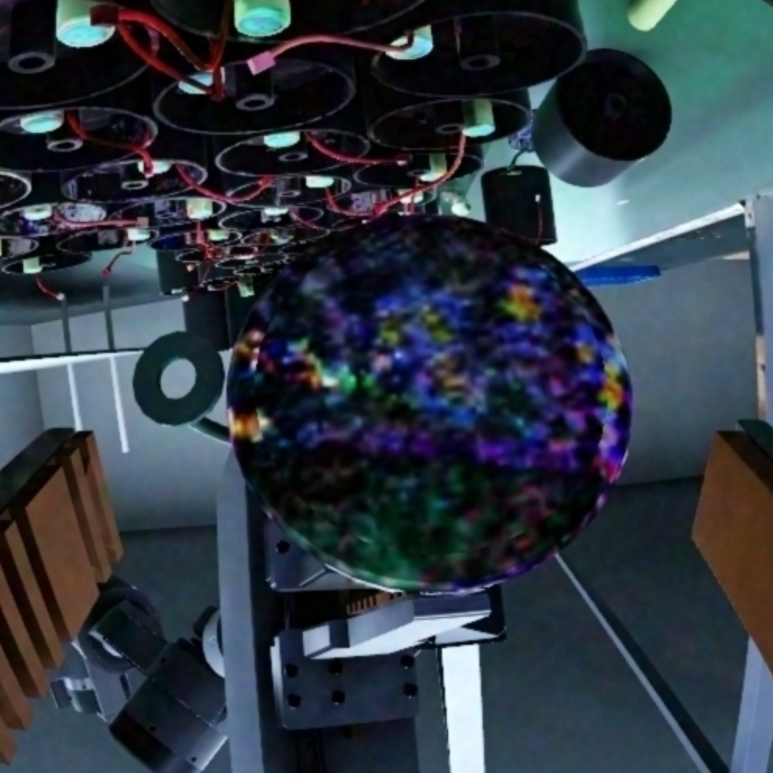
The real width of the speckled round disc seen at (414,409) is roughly 3 inches.
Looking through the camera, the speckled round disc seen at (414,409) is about 4 inches away.
